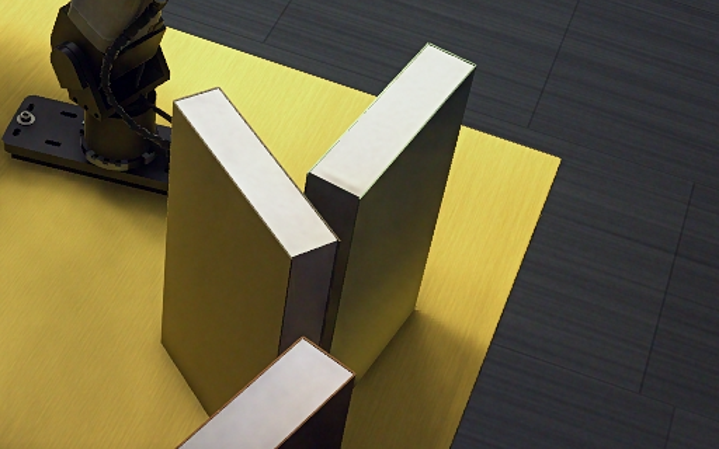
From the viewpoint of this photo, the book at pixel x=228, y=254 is 100 cm away.
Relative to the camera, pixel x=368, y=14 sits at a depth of 274 cm.
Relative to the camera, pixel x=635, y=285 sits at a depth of 234 cm.
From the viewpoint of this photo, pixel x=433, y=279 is 127 cm away.
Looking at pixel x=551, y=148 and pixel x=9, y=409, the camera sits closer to pixel x=9, y=409.
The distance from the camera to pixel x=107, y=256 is 125 cm.
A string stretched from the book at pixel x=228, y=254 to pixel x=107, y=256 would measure 28 cm.
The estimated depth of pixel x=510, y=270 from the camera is 129 cm.
